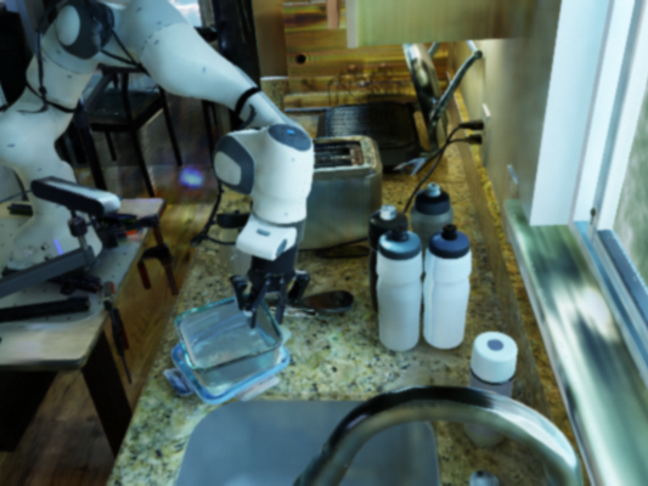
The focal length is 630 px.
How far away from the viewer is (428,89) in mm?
1479

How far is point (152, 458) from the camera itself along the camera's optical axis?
3.112ft

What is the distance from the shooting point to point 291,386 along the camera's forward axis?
3.454ft

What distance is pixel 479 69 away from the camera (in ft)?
4.877

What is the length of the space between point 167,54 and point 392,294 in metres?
0.542

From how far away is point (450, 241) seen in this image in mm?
996

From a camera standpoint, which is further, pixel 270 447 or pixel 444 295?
pixel 270 447

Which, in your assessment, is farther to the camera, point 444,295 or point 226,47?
point 226,47

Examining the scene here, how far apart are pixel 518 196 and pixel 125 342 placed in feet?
3.217

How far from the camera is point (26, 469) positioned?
6.682 feet

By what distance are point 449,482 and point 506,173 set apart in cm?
57.4

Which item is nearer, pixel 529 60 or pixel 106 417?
pixel 529 60

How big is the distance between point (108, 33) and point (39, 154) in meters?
0.356

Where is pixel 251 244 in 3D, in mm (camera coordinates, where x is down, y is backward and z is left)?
(3, -943, 110)

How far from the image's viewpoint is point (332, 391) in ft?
3.428

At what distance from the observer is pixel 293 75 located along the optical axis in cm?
197.2

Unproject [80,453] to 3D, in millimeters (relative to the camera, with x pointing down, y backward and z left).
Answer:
(703, -2076, 810)
